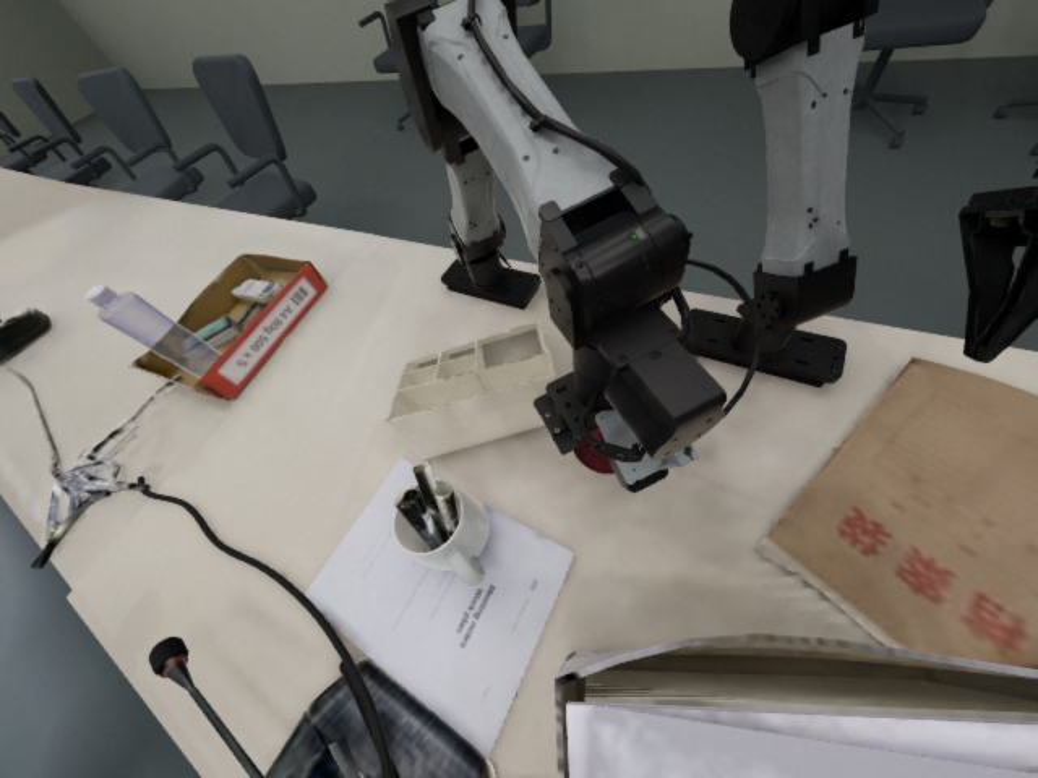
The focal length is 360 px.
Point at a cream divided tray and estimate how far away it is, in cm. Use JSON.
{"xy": [446, 407], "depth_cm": 45.2}
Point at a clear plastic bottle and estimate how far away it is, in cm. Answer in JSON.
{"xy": [127, 313], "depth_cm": 54.9}
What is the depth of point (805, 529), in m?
0.40
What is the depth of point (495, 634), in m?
0.41
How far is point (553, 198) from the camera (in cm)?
21.3
